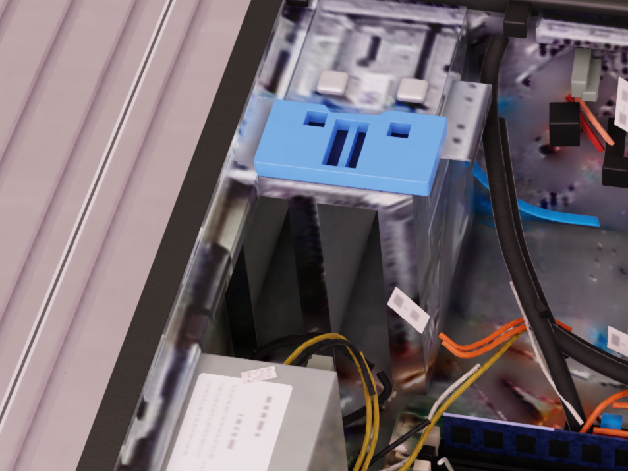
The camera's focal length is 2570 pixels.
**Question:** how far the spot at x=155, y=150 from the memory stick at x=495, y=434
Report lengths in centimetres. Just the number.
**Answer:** 32

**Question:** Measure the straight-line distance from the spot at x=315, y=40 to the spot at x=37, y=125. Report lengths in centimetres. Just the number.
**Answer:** 27

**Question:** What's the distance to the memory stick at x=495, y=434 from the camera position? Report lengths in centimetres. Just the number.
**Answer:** 130

